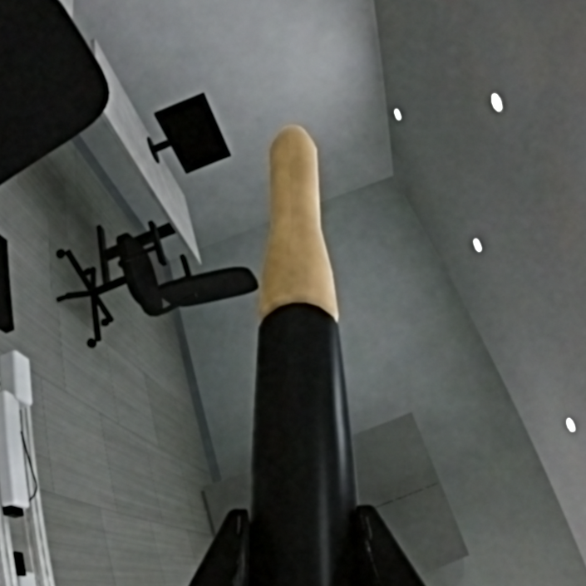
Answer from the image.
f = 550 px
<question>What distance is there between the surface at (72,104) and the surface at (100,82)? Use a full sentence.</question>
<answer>The distance of the surface at (72,104) from the surface at (100,82) is about 0.083 metres.</answer>
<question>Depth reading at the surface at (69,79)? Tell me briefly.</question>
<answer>The surface at (69,79) sits 1.102 metres from the camera.</answer>
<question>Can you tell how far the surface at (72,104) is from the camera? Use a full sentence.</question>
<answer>From the viewpoint of this photo, the surface at (72,104) is 1.163 metres away.</answer>
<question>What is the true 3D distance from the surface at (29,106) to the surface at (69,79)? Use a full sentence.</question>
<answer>A string stretched from the surface at (29,106) to the surface at (69,79) would measure 0.112 metres.</answer>
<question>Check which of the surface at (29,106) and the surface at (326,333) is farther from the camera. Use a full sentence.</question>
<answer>Measured from the camera, the farther of the surface at (29,106) and the surface at (326,333) is the surface at (29,106).</answer>
